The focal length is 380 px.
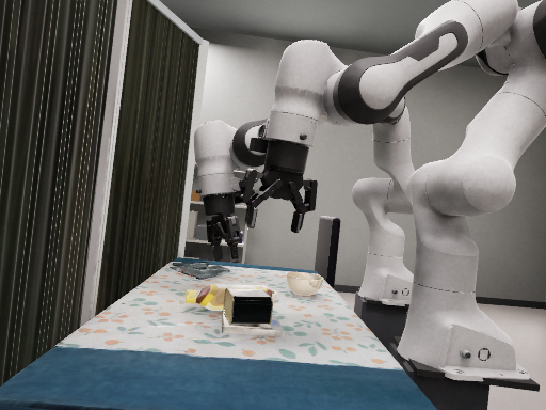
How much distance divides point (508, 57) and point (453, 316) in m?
0.510

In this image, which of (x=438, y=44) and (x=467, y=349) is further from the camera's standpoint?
(x=467, y=349)

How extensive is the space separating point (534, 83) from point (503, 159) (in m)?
0.185

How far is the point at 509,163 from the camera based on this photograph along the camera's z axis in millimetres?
645

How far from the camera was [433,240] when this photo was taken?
70.4 cm

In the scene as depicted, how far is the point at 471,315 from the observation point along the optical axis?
0.678 m

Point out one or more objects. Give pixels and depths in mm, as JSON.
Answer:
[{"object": "digital scale", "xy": [255, 330], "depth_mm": 760}, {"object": "beige bowl", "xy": [305, 287], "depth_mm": 1117}, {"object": "grey cloth", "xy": [195, 269], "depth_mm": 1295}, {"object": "black rectangular tin", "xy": [250, 310], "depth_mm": 760}]

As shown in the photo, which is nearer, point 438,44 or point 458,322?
point 438,44

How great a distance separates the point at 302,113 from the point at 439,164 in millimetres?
285

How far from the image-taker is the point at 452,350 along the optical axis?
2.178 feet

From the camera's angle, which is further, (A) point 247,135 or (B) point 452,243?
(A) point 247,135

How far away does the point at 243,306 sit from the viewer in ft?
2.481

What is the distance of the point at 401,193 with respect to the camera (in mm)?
1156

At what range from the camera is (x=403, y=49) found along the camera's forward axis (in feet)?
1.936

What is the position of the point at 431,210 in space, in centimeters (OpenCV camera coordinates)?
(31.1, 1.2, 74.1)

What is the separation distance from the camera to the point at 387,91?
57.2 cm

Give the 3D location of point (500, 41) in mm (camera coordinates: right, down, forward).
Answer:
(428, -308, 710)

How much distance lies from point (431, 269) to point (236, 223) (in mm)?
420
